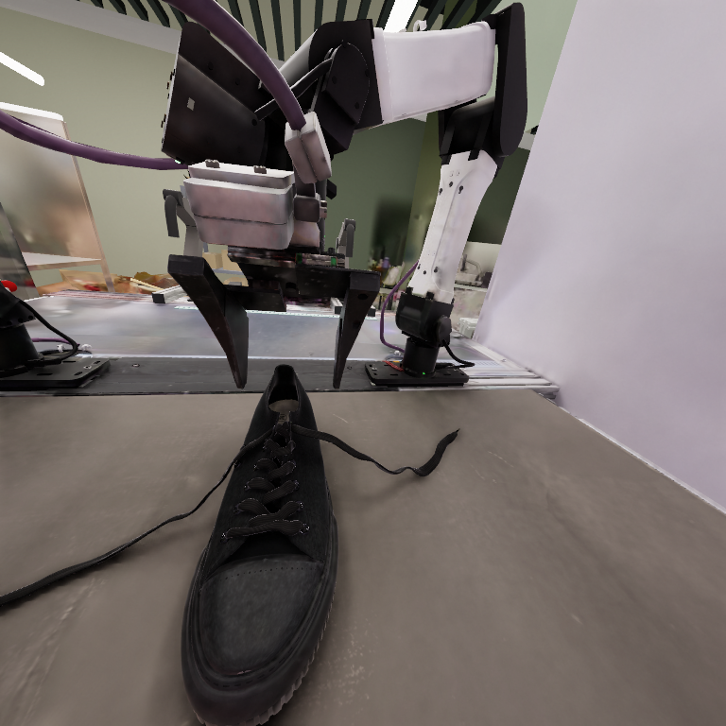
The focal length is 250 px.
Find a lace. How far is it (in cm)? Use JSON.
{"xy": [421, 472], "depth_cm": 26.9}
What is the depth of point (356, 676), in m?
0.139
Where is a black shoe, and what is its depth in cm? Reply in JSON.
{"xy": [256, 573], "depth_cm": 13.9}
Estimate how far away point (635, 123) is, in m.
0.411
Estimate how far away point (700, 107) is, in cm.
34.3
